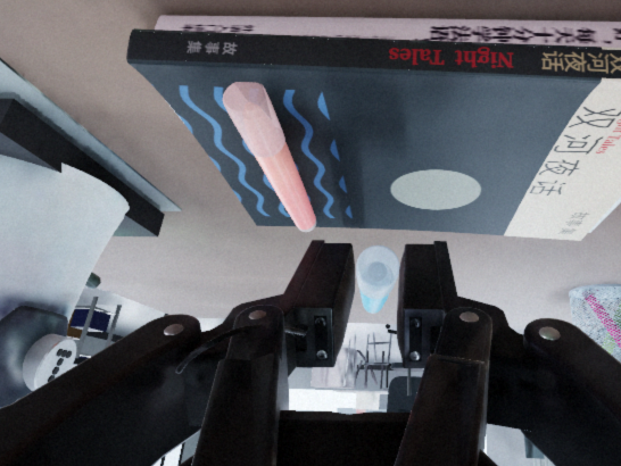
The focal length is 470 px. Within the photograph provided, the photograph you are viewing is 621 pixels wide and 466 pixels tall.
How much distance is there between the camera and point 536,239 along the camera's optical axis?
16.76 inches

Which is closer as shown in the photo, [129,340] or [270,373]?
[270,373]

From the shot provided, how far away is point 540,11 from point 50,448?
0.673 feet

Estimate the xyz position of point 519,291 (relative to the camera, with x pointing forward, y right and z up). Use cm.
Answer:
(62.1, 29.2, -8.0)

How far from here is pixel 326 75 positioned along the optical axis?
6.20 inches

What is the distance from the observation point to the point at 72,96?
289 millimetres

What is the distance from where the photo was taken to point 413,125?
0.18m

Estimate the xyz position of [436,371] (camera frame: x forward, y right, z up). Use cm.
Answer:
(9.2, 2.5, -2.6)

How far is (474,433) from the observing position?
0.249ft

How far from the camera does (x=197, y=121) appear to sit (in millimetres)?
206

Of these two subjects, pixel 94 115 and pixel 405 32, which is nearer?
pixel 405 32

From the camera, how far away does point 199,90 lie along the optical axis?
0.18 metres

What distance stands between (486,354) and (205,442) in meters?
0.06

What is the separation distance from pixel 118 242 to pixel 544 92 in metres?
0.51

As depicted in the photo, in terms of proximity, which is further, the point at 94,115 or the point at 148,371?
the point at 94,115

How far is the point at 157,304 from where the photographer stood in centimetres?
91.1

